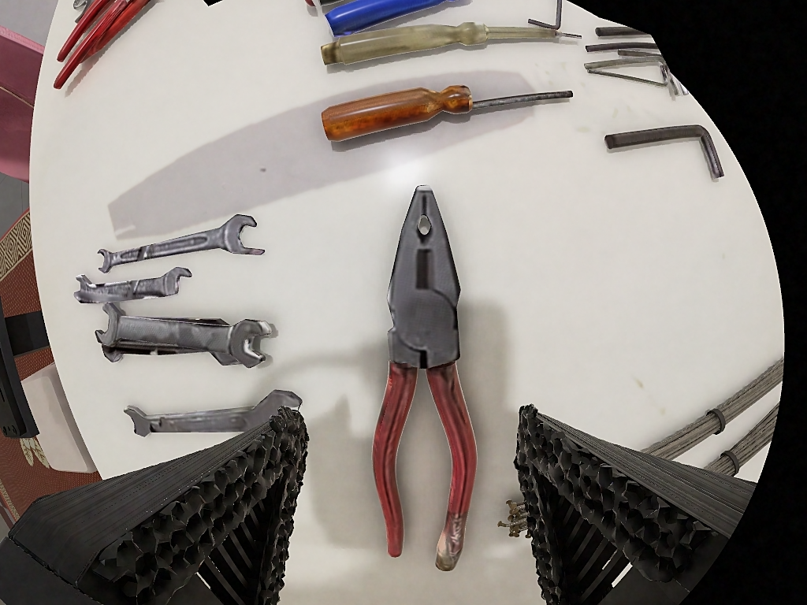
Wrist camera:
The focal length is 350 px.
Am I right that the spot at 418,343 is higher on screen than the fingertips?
Yes.
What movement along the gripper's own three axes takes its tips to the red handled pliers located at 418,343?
Right by 4 millimetres, up by 2 millimetres, forward by 55 millimetres.
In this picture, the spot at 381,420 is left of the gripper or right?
Left.
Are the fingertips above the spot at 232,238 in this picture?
No.
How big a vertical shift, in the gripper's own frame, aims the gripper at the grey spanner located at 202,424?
Down by 54 millimetres.
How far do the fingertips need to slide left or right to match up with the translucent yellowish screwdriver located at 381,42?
Left by 13 millimetres.
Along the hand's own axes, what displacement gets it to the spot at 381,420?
Left by 12 millimetres, down by 36 millimetres, forward by 50 millimetres.
